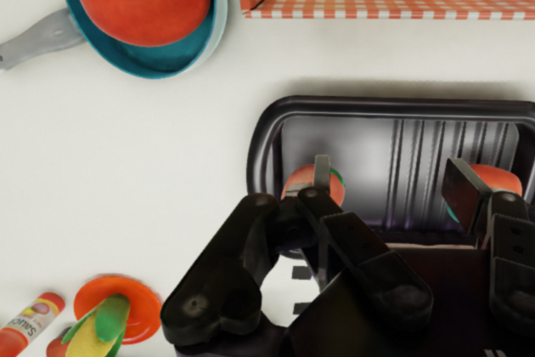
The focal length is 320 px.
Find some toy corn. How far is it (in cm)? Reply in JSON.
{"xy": [101, 332], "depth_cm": 31.1}
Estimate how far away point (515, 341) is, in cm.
6.8
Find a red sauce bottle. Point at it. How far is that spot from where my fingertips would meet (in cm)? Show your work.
Where the fingertips would meet: pixel (384, 170), depth ≈ 17.0 cm
Red sauce bottle: pixel (40, 317), depth ≈ 34.6 cm
Ahead = object depth − fingertip depth = 34.6 − 17.0 = 17.6 cm
Right of the fingertips ≈ -33.5 cm
Down from the fingertips ≈ 16.6 cm
Distance = √(ahead² + right² + down²) = √(17.6² + (-33.5)² + 16.6²) = 41.3 cm
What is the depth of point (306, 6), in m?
0.164
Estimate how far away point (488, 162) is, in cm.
28.2
